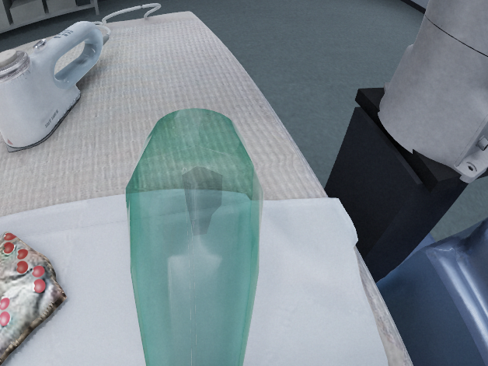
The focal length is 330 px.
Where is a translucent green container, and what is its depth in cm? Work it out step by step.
Pixel: (206, 169)
Edges: (135, 300), (255, 291)
Apparent size = sqrt((255 - 135)^2 + (300 - 291)^2) = 120 px
Physical size: about 6.9 cm
Distance from the camera = focal length * physical size / apparent size = 330 * 6.9 / 120 = 19.0 cm
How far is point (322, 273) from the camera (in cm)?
24.8
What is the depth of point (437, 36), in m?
0.239
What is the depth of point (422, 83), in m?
0.280
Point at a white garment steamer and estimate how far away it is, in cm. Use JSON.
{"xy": [45, 99], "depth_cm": 33.9}
